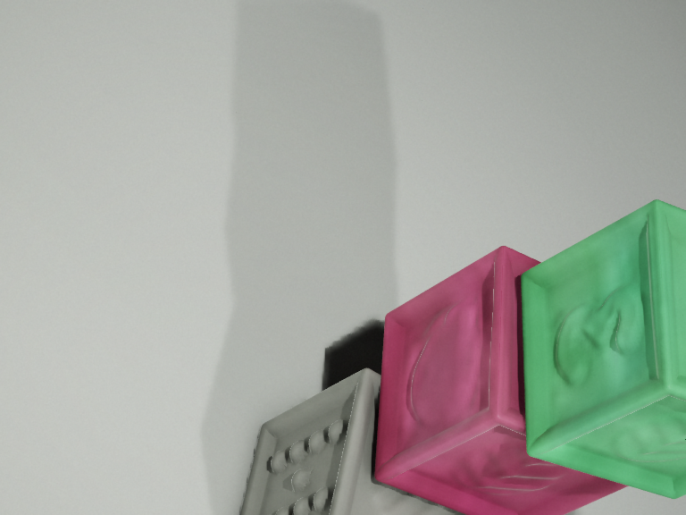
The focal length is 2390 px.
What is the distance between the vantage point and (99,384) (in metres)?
0.69

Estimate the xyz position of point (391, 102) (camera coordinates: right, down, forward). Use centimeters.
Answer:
(1.6, -5.2, 80.0)

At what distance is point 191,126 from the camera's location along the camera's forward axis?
29.28 inches

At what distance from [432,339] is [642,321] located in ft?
0.26

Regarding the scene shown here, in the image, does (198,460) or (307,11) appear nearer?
(198,460)

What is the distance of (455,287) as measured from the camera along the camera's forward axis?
0.67 m

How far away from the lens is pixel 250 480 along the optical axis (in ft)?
2.31

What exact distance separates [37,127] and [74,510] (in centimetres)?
11.7

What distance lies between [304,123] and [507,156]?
0.286 ft

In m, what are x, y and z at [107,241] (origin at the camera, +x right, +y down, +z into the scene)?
(-0.070, -0.005, 0.708)

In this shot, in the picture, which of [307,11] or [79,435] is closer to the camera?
[79,435]

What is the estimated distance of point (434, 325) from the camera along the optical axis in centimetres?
67.0

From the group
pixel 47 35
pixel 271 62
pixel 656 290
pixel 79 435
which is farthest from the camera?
pixel 271 62

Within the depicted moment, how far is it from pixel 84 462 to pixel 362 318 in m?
0.12

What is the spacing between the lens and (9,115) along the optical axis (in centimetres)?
70.3

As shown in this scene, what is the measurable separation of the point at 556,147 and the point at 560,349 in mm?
221

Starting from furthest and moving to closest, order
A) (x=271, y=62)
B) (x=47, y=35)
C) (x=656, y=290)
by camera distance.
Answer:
1. (x=271, y=62)
2. (x=47, y=35)
3. (x=656, y=290)

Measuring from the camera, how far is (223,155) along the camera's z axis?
74.7cm

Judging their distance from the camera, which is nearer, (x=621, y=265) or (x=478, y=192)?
(x=621, y=265)

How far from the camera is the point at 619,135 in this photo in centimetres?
86.4

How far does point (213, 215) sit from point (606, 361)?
0.544 feet

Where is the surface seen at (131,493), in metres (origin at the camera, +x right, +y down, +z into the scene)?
(-0.060, 0.067, 0.680)

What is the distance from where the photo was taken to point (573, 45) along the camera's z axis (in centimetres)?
86.7
